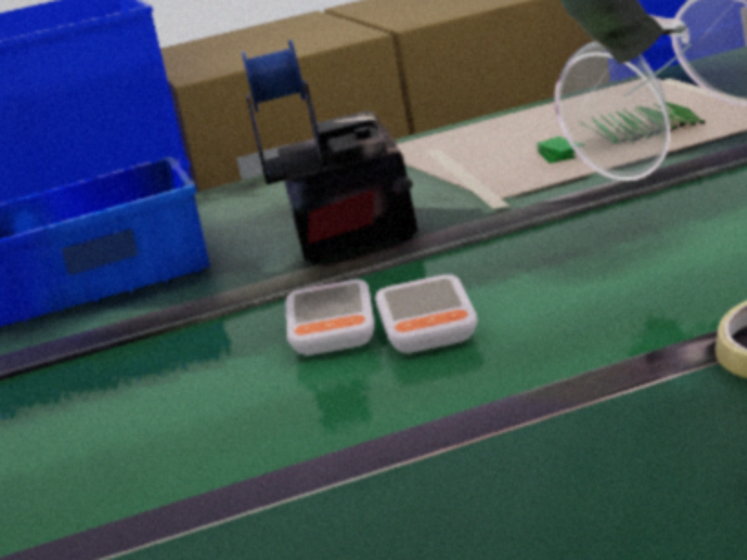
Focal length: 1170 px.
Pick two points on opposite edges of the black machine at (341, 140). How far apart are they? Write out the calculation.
Real span ~ 13.9 cm
Edges: (261, 161), (390, 128)
Span in the image = sqrt((390 - 261)**2 + (161 - 128)**2) = 133 px
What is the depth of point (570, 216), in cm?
111.8
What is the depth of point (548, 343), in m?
0.873
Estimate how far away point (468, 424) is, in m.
0.769
